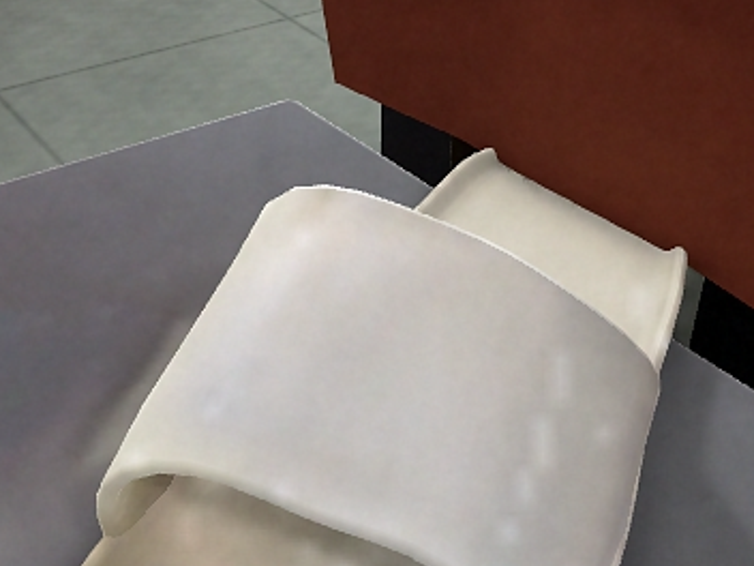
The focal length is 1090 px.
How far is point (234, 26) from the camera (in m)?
2.15
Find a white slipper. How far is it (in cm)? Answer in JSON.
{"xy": [502, 386], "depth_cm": 22.3}
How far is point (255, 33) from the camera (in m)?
2.13
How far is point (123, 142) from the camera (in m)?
1.76
